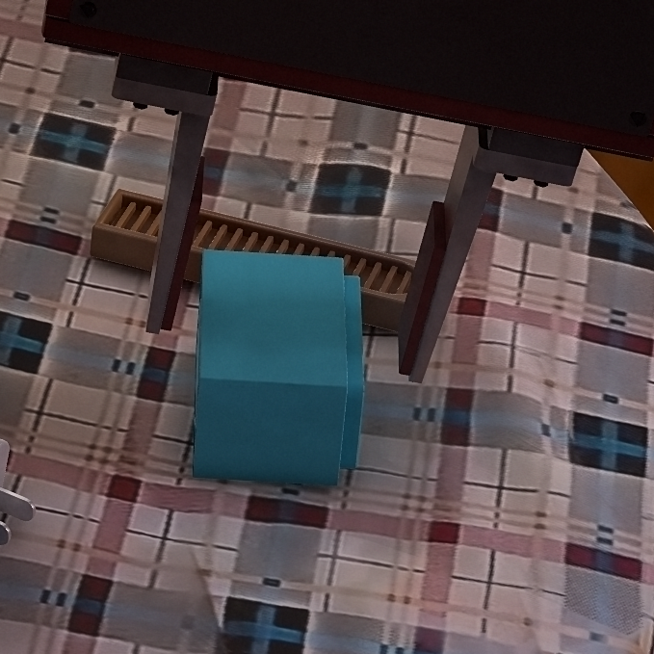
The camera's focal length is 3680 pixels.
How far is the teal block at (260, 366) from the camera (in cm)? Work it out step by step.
Actual size ≈ 4.4 cm
Edge pixels: (195, 363), (363, 373)
Apparent size = √((363 - 195)² + (373 - 363)²) = 168 px
Depth = focal length · actual size / apparent size = 3680 · 4.4 / 168 = 96.4 cm
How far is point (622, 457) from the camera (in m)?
1.00
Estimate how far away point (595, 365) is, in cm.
103.6
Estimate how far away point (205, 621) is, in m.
0.91
